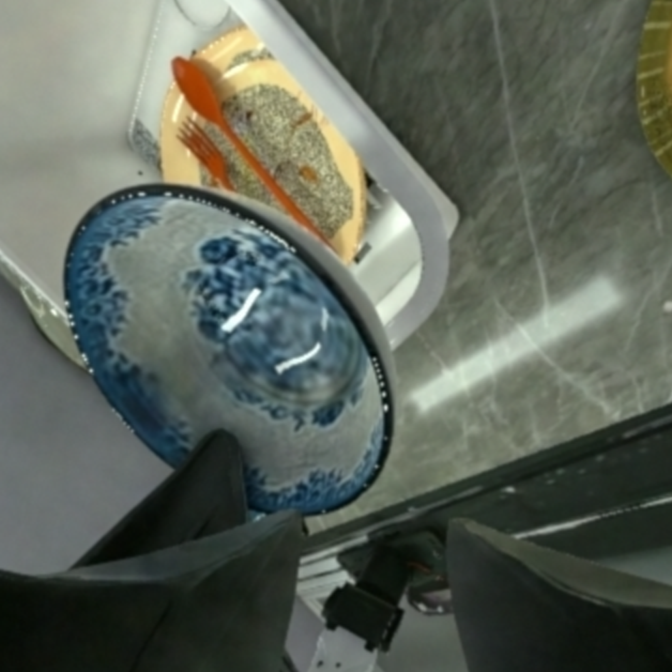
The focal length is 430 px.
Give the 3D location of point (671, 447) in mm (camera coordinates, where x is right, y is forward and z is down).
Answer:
(283, 330, 98)

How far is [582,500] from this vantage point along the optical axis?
15.13 inches

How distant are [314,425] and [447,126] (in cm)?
25.9

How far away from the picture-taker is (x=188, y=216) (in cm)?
14.6

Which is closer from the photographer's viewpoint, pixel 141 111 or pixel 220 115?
pixel 220 115

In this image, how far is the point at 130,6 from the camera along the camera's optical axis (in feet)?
1.302

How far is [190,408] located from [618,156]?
0.307m

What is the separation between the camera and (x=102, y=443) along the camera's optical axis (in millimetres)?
690

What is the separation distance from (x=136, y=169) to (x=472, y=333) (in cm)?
36.4

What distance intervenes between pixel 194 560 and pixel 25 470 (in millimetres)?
718

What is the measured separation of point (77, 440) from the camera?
672 mm

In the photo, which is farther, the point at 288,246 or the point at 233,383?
the point at 233,383

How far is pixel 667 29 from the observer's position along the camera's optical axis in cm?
25.7

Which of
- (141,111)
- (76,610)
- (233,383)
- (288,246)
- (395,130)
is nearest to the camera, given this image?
(76,610)

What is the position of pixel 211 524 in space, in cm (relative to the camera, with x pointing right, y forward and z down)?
(-4.8, 15.8, 7.6)

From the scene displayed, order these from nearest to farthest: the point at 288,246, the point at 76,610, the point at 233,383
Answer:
the point at 76,610, the point at 288,246, the point at 233,383

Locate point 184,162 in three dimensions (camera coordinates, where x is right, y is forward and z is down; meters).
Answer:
(-0.133, 0.431, -0.144)

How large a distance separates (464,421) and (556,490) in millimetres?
116

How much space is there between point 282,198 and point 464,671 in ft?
2.362

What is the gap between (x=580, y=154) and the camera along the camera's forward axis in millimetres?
305

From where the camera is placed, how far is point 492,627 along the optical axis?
0.217 feet

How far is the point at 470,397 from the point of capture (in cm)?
40.7
